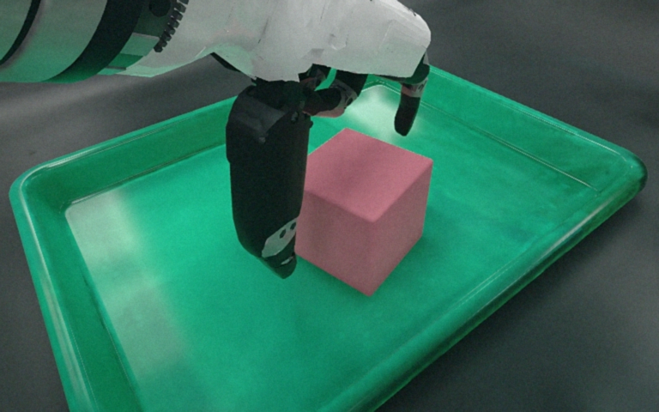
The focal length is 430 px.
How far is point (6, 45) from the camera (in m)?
0.060
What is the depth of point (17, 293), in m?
0.249
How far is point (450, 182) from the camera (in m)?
0.307
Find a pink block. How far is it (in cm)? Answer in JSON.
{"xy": [362, 242], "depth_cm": 21.0}
